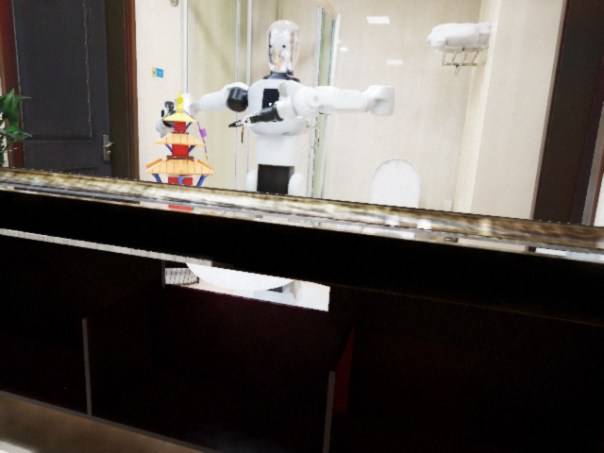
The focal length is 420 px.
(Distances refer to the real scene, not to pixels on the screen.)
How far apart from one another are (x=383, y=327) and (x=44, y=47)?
6.704ft

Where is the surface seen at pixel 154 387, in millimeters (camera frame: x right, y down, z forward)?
(-533, 580, 1518)

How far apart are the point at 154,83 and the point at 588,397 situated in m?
2.698

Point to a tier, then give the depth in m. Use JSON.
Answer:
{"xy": [177, 147], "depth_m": 1.547}

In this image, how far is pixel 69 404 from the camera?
140.0 cm

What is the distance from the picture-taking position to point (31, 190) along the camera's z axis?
206.5cm

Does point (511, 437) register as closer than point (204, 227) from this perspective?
No

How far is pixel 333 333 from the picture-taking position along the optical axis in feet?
4.612

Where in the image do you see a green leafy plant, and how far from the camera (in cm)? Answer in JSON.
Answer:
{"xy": [8, 113], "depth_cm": 150.5}

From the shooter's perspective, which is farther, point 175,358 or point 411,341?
point 175,358

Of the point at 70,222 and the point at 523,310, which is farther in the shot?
the point at 70,222

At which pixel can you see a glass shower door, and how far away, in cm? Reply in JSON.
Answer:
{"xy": [244, 10], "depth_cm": 279.4}

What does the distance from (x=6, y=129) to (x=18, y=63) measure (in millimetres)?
578

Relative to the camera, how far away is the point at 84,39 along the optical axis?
2.262 m

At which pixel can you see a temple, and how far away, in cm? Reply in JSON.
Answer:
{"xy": [184, 168], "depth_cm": 151.1}

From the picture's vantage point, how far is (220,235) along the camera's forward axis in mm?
1103

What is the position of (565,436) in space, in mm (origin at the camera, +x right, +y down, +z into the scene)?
(789, 628, 1259)

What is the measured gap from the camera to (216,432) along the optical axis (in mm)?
1310

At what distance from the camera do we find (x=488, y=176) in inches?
88.67

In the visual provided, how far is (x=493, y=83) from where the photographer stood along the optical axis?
2162mm

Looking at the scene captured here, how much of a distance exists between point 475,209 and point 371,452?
1.490 meters
